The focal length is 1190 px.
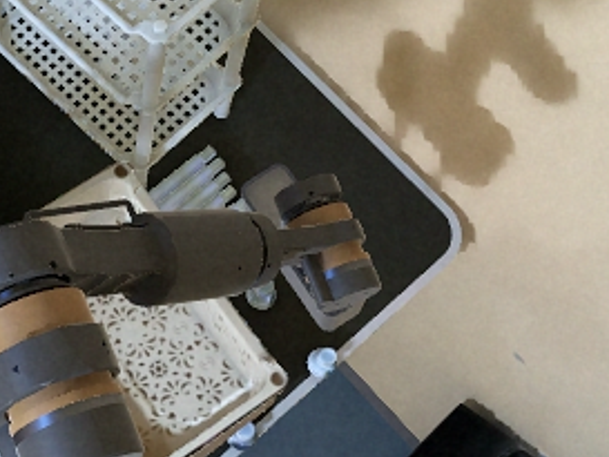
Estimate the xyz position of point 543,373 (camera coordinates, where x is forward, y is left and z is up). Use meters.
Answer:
(1.584, -0.304, -0.186)

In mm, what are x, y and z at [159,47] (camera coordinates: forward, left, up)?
(1081, 132, 165)

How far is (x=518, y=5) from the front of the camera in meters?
1.156

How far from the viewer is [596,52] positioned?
3.668 ft

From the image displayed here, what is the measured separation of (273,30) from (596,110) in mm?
507

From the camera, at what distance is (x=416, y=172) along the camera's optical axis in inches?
59.05

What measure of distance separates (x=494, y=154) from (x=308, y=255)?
0.516 metres

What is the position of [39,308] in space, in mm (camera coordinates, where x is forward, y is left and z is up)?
(637, 144, -44)

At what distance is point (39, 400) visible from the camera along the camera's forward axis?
62.5 cm

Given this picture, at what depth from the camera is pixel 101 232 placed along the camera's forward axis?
2.349 ft

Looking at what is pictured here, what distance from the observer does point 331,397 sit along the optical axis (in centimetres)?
212.6

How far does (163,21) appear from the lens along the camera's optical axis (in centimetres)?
106.2

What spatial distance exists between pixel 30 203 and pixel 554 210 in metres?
0.587

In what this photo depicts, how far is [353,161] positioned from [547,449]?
542 millimetres

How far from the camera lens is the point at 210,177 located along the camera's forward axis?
4.598ft

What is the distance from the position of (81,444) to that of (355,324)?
0.787m

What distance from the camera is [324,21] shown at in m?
1.433
